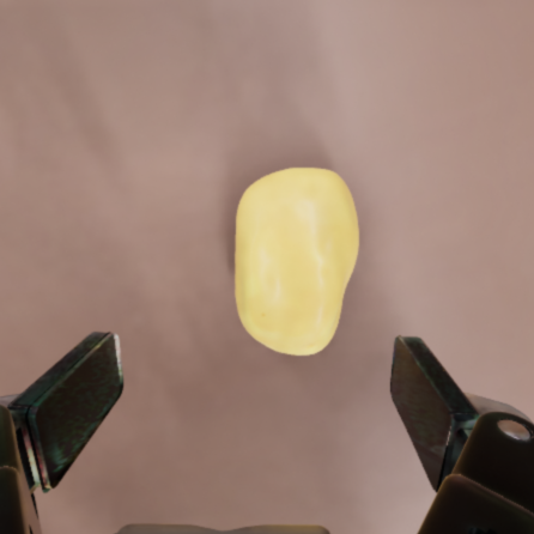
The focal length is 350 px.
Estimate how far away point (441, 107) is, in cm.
17.1
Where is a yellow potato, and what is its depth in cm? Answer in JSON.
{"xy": [298, 244], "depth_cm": 14.6}
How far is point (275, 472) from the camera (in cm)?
25.8
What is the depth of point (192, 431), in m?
0.246
